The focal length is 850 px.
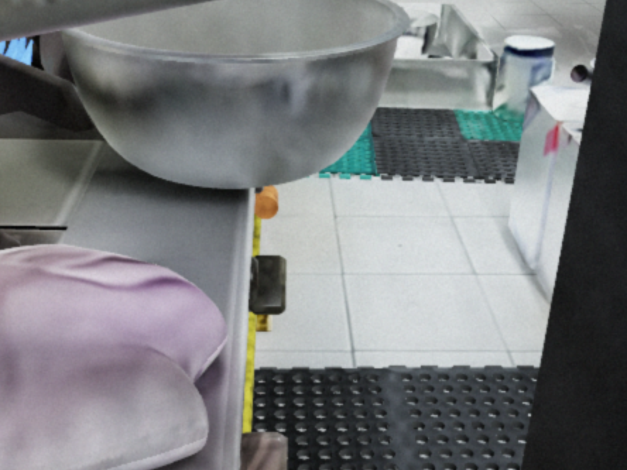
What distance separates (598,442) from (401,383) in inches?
48.99

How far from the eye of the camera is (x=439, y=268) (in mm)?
1952

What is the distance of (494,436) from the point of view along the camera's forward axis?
4.644ft

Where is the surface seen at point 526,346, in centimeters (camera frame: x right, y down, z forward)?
(41.6, 21.8, 168.1)

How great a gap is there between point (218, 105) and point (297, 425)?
1169 millimetres

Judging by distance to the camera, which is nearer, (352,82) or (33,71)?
(352,82)

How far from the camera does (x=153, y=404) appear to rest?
0.20m

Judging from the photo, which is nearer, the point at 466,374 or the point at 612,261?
the point at 612,261

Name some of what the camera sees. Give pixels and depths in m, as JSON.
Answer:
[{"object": "pink cloth", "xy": [82, 326], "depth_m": 0.224}]

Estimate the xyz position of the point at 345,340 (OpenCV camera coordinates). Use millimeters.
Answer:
(62, 208, 1678)

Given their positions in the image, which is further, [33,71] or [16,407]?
[33,71]

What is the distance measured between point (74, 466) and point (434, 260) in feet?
5.98

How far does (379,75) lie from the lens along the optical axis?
1.165 feet

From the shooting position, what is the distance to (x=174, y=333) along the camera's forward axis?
237 millimetres

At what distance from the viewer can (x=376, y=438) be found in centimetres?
140.2

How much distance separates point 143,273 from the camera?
25.4 centimetres

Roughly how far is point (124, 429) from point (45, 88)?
284 millimetres

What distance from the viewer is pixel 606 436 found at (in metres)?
0.30
